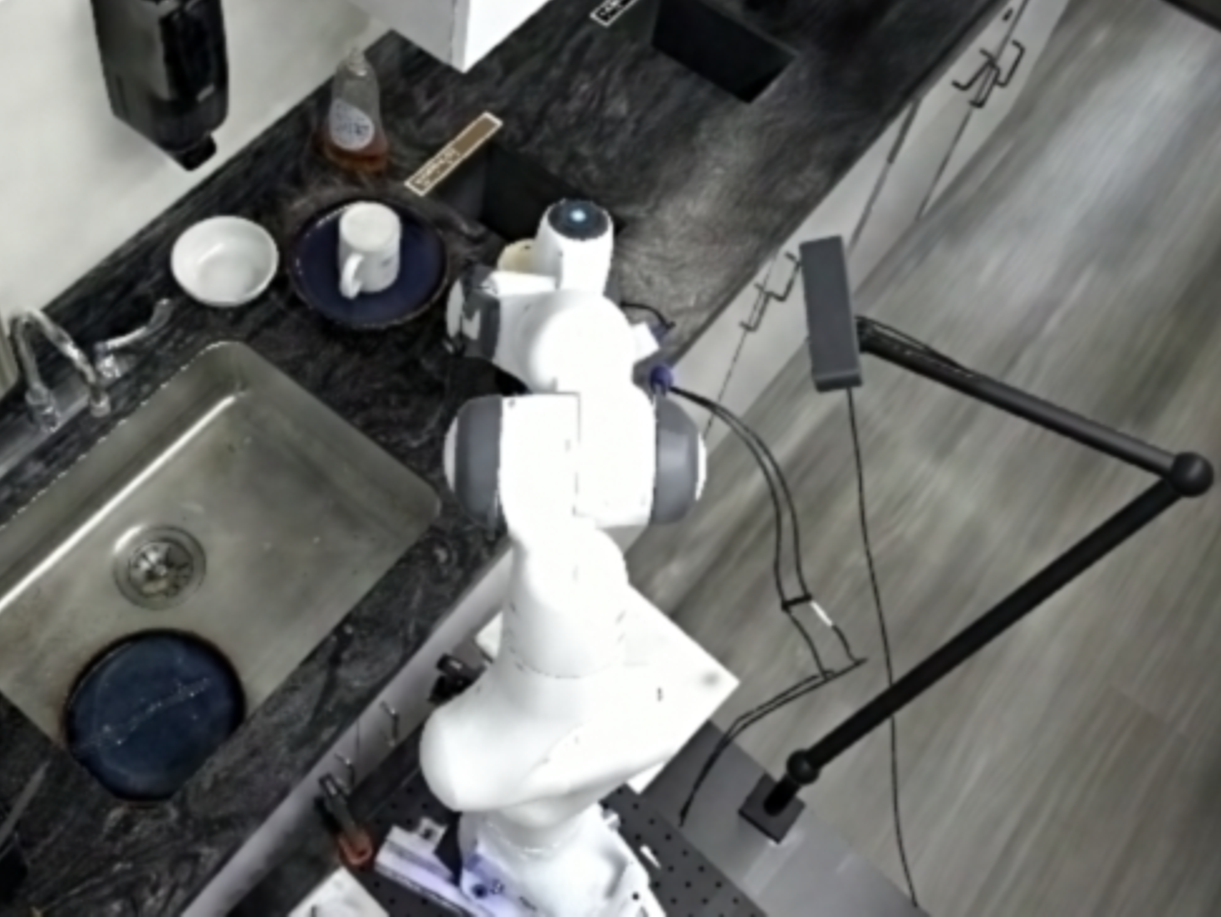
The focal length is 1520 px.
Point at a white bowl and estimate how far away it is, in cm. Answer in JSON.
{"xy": [232, 252], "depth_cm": 208.2}
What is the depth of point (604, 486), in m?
1.243
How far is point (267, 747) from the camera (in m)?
1.707
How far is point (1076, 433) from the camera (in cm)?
143.5
